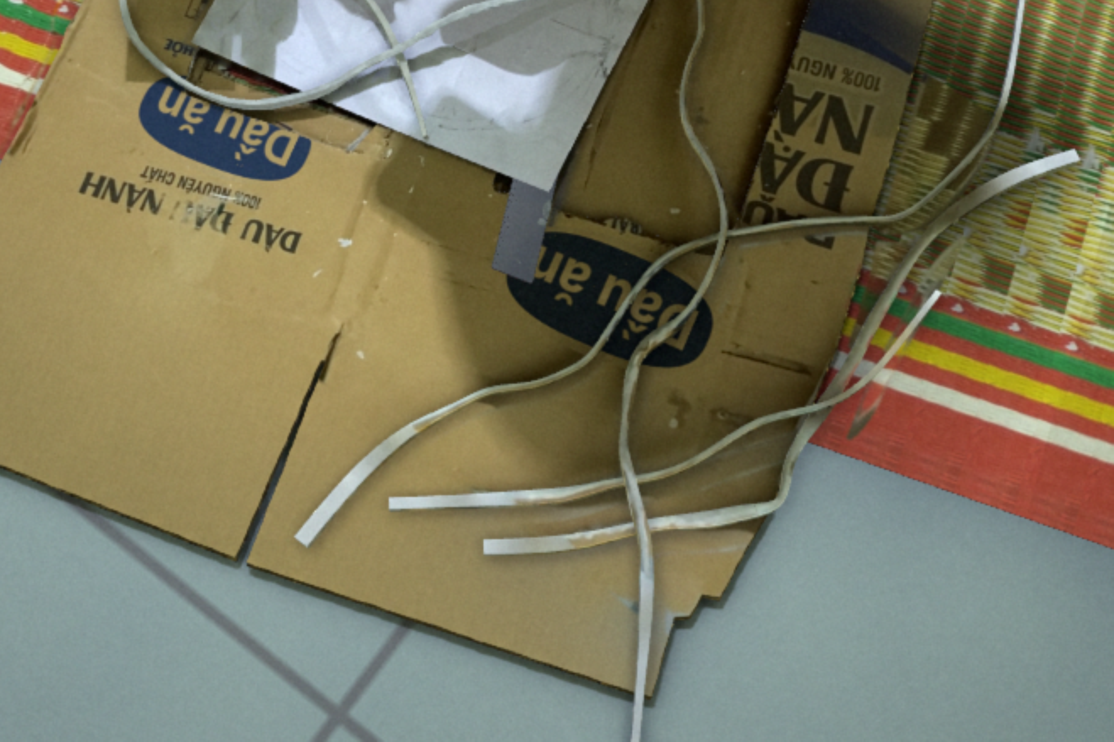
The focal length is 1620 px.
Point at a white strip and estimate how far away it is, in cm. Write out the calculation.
Location: (570, 492)
Endpoints: (389, 508), (613, 489)
Size in pixels = √((613 - 389)² + (508 - 489)²) = 225 px
Physical size ≈ 14.1 cm
Depth = focal length · physical size / size in pixels = 1620 · 14.1 / 225 = 101.5 cm
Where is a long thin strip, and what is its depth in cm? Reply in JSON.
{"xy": [144, 51], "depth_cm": 111.1}
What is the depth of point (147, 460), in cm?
103.7
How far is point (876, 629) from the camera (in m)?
1.00
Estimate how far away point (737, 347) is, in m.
1.05
